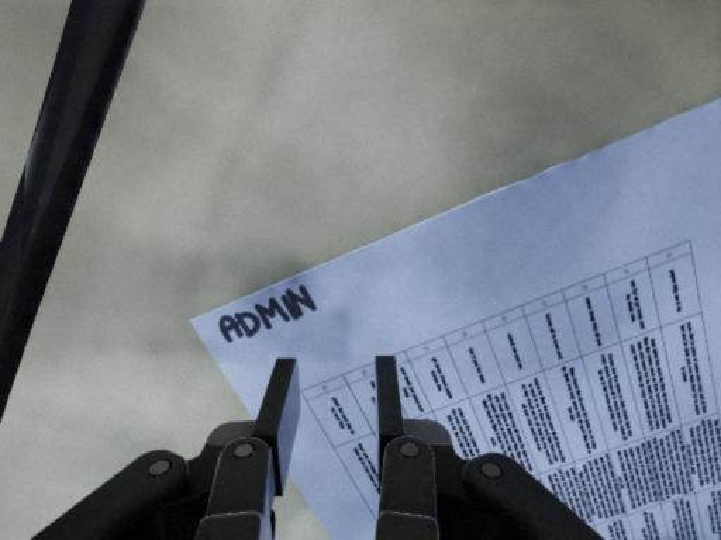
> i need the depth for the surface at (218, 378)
The distance between the camera and the surface at (218, 378) comes out to 18.0 centimetres.
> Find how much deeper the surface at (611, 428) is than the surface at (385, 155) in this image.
Measured from the camera, the surface at (611, 428) sits behind the surface at (385, 155) by 4.4 centimetres.
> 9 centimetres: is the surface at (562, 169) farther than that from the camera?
Yes
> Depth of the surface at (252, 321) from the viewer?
The surface at (252, 321) is at a depth of 16.9 centimetres.
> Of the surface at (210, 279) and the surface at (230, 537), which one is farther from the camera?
Of the surface at (230, 537) and the surface at (210, 279), the one farther from the camera is the surface at (210, 279).
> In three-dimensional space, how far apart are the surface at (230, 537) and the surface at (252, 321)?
Going straight from the surface at (230, 537) to the surface at (252, 321) covers 9.4 centimetres.
